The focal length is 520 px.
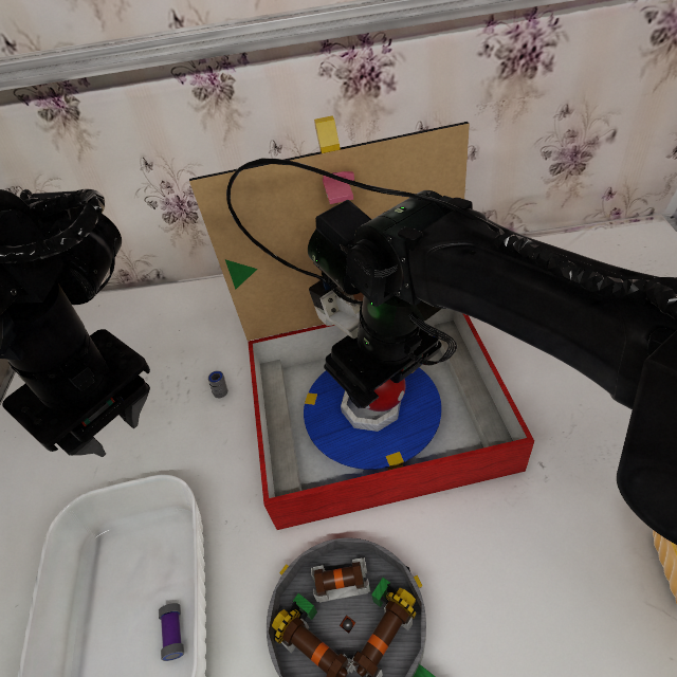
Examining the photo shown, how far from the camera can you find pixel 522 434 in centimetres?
58.2

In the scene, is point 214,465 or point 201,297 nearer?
point 214,465

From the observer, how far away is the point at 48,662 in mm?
502

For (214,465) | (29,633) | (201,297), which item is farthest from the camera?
(201,297)

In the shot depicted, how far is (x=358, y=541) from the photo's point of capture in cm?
54.1

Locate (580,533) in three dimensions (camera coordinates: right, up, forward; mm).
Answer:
(260, -210, 560)

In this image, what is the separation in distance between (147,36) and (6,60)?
6.94 inches

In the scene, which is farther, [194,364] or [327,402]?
[194,364]

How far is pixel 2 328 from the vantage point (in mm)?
336

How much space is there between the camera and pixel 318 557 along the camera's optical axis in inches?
21.91

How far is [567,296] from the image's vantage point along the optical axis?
0.297 m

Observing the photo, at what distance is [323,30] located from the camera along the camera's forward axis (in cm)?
64.0

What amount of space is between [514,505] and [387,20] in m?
0.597

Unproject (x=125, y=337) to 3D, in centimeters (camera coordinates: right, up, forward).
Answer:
(-34.9, 0.1, 85.1)

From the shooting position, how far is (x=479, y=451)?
1.852 feet

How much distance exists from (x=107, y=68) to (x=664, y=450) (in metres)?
0.716

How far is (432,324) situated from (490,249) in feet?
1.366
